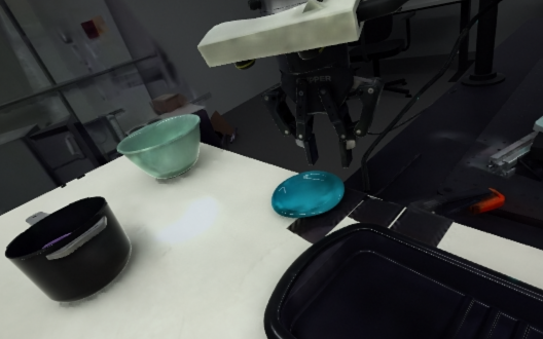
Query: How far from the black saucepan near column 83, row 275 is the large mint green bowl near column 181, row 147, in m? A rough figure will do.
Result: 0.26 metres
Query: How far from the camera would you say the spot at column 392, row 263 is, in m? A rough figure will do.
Result: 0.29 metres
Query: depth of the large mint green bowl near column 181, row 147
(Unit: m) A rough figure will do.
Result: 0.54 metres
Query: Compute the depth of the black saucepan near column 83, row 275 in camera coordinates. (Unit: m) A rough figure will do.
Result: 0.34 metres
Query: Depth of the spot at column 336, row 300 from the viewer, in m? A rough figure will do.
Result: 0.27 metres
